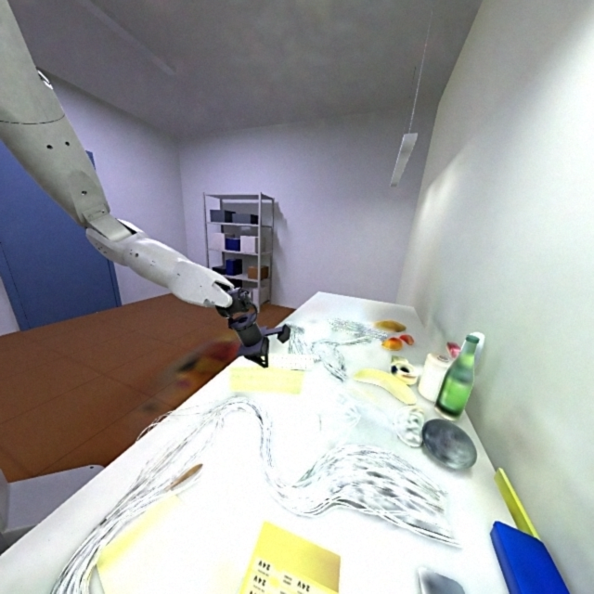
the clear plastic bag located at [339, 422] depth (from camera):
57.5 centimetres
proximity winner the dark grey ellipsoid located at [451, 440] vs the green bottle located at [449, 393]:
the dark grey ellipsoid
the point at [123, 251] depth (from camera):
53.5 centimetres
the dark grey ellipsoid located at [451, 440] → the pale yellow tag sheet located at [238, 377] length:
56.7 centimetres
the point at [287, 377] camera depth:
61.4 centimetres
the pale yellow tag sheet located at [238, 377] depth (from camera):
61.3 centimetres
